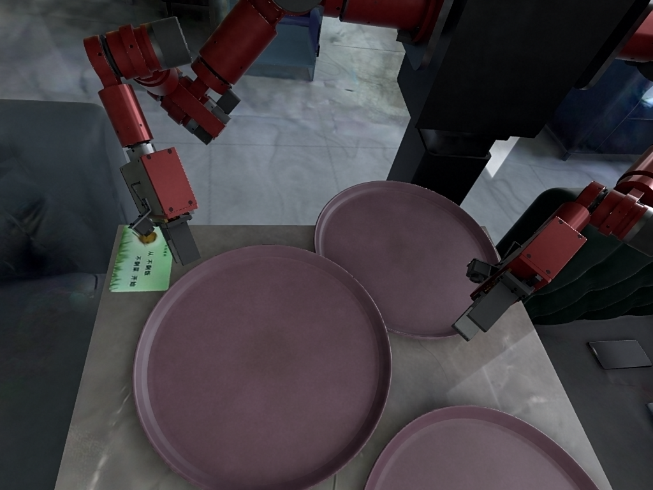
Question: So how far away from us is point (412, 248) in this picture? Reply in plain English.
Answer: Roughly 72.2 cm.

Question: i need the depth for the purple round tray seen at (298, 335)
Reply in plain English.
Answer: Roughly 56.5 cm.

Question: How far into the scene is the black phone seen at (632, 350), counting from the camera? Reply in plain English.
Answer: Looks like 102.3 cm.

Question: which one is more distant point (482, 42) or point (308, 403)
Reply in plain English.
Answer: Point (482, 42), I'd say.

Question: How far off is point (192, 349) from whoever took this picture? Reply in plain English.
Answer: About 53.6 cm.

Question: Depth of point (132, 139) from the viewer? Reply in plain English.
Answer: 50.8 cm.

